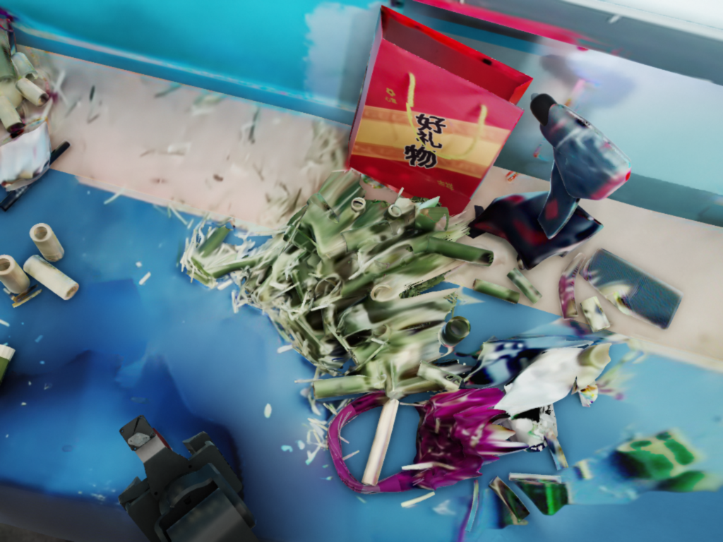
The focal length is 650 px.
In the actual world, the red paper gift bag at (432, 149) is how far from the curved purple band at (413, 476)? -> They're about 43.6 centimetres apart.
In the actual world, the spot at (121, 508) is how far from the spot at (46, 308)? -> They're about 27.3 centimetres apart.
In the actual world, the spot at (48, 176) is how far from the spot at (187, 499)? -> They're about 53.9 centimetres apart.
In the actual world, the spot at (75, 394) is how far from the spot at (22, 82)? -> They're about 47.0 centimetres apart.
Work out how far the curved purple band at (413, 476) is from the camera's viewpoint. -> The curved purple band at (413, 476) sits about 81.6 centimetres away.
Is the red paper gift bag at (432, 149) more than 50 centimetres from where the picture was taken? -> Yes
